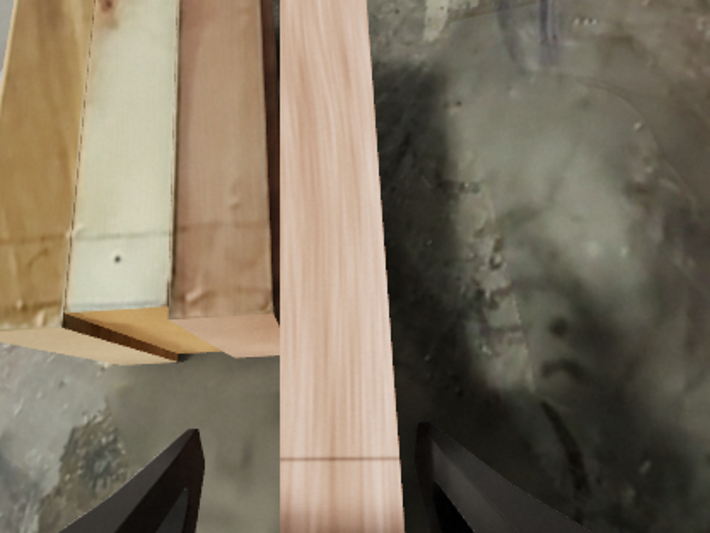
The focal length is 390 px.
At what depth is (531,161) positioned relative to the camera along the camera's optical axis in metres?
0.206

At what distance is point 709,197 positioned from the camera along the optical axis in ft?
0.685

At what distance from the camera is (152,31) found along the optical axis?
0.355ft

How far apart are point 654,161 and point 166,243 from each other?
8.79 inches

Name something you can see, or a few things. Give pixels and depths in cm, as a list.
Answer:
- pinkish brown block (337, 228): 9.4 cm

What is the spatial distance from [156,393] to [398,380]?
0.333ft

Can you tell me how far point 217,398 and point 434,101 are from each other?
0.578ft

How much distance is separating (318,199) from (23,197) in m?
0.074

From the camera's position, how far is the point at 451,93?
0.704ft

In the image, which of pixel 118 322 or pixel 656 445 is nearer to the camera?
pixel 118 322

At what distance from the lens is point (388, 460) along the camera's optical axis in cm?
7.7

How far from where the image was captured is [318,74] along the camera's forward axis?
0.354ft

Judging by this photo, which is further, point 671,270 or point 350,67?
point 671,270

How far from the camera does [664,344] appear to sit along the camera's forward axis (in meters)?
0.182

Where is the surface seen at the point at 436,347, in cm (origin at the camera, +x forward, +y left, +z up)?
(16.9, -3.1, -3.6)

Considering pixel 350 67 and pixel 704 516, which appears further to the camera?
pixel 704 516

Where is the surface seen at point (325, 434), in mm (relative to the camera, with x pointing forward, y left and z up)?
(77, 7, -35)

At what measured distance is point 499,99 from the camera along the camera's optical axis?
0.708 ft
